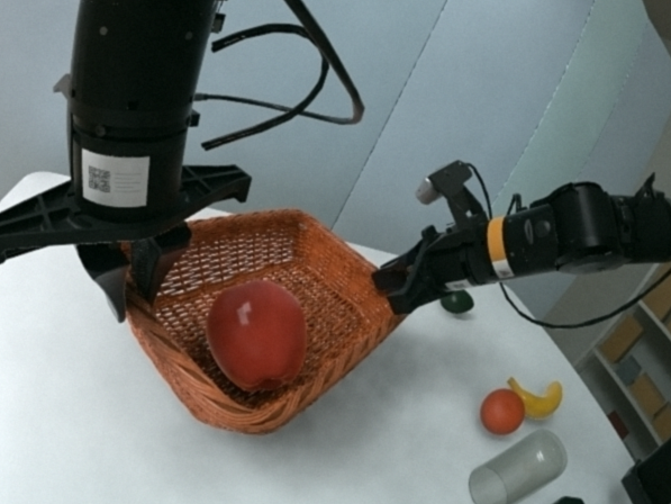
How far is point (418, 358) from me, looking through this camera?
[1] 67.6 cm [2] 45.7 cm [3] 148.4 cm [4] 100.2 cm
[2] 45.7 cm
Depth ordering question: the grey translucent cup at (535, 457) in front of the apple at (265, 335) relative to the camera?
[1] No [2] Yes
[1] No
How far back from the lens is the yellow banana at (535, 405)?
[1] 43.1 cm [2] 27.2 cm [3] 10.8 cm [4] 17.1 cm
[1] 43.1 cm
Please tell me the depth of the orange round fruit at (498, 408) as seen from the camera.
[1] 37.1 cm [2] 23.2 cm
[1] 37.1 cm
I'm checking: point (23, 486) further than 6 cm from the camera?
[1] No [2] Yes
[2] Yes
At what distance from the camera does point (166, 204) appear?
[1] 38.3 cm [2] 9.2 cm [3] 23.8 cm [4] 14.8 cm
[4] 14.8 cm
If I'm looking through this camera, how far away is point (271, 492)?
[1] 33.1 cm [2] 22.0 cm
[2] 22.0 cm
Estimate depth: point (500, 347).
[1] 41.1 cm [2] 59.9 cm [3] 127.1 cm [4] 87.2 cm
[2] 59.9 cm
